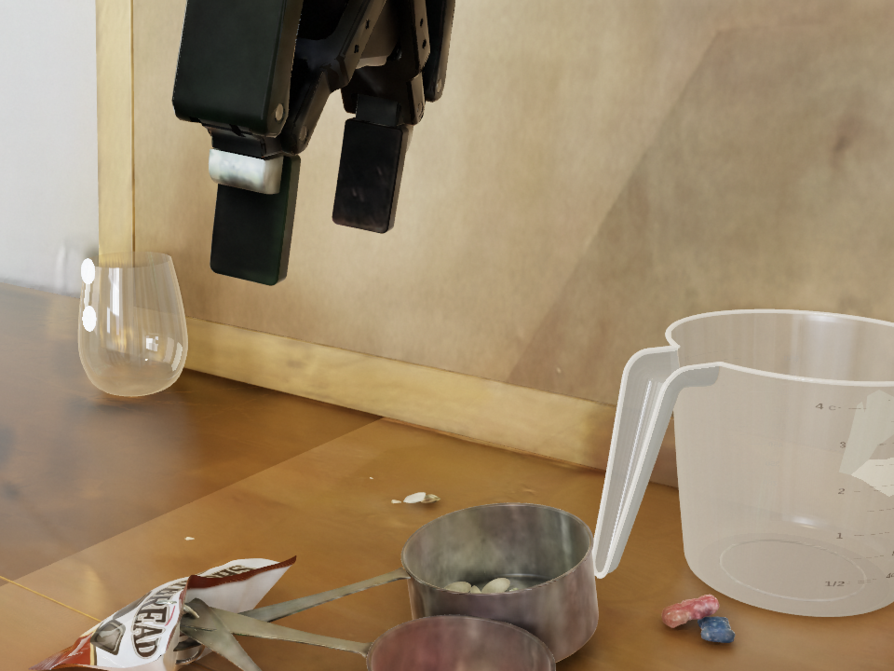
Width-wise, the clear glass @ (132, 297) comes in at 3 inches.
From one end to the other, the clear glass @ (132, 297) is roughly 4 inches.
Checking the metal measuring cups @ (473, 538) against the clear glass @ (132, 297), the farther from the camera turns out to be the clear glass.
